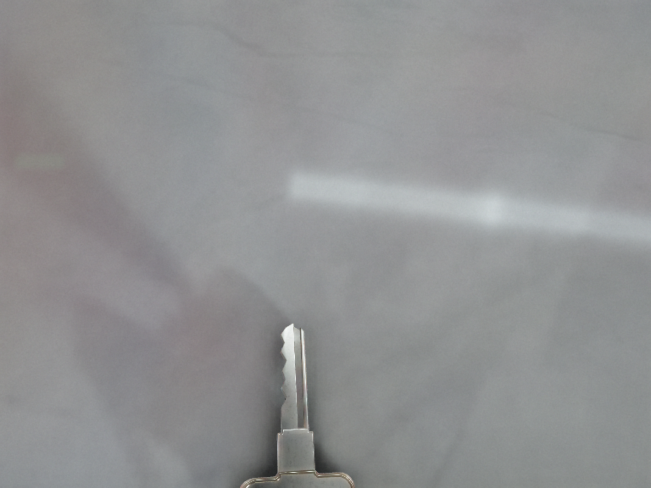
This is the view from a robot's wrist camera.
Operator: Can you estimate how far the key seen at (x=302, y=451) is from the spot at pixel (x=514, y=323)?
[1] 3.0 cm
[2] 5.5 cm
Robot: 2
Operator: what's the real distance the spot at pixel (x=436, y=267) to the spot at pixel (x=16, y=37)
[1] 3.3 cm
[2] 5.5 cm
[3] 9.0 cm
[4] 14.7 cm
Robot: 4
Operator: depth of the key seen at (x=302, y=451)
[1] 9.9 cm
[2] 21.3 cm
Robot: 1
